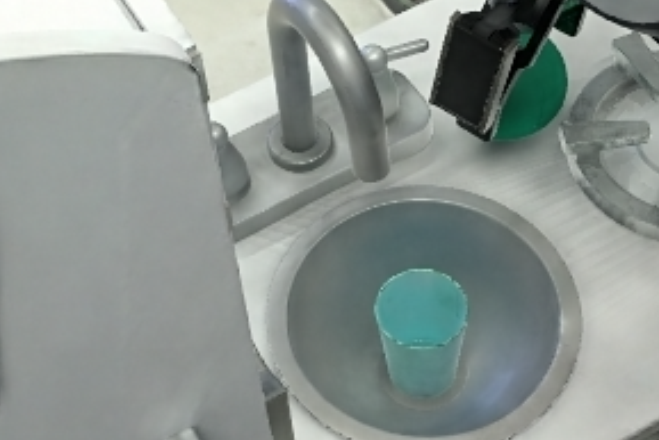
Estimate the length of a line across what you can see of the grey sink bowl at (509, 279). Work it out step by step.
Actual span ≈ 16.3 cm
Edges: (266, 321), (580, 321)
Span in pixels = 580 - 266 = 314 px
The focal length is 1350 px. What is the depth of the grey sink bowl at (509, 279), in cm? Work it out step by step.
Distance = focal length × actual span / span in pixels = 1350 × 16.3 / 314 = 70.1 cm
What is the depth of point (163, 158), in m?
0.34
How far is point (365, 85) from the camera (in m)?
0.63
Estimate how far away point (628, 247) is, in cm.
72.9
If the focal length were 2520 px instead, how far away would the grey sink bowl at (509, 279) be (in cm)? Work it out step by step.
Distance = focal length × actual span / span in pixels = 2520 × 16.3 / 314 = 130.8 cm
